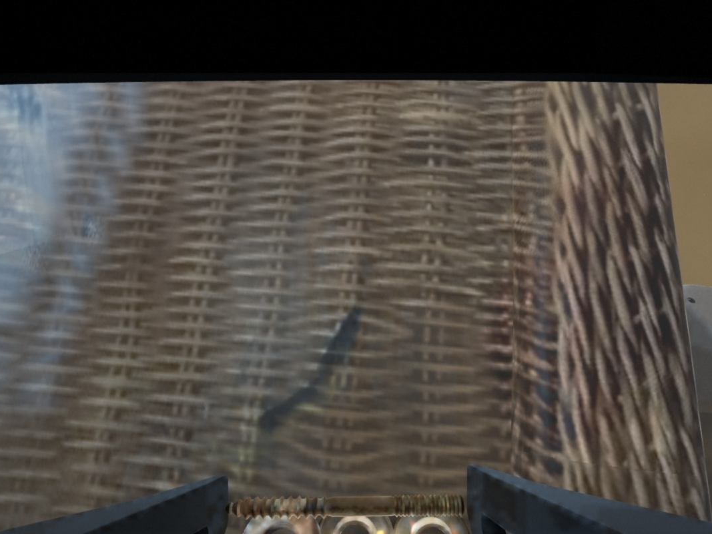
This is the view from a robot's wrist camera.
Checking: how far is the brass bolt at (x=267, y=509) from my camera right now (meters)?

0.114 meters

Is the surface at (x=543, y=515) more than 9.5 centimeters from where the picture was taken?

No

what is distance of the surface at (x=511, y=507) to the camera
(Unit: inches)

3.3 inches

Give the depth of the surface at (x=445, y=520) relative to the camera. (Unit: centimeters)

12.8 centimeters

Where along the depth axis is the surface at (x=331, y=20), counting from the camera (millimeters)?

29 millimeters

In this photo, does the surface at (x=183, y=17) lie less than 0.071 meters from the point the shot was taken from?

Yes

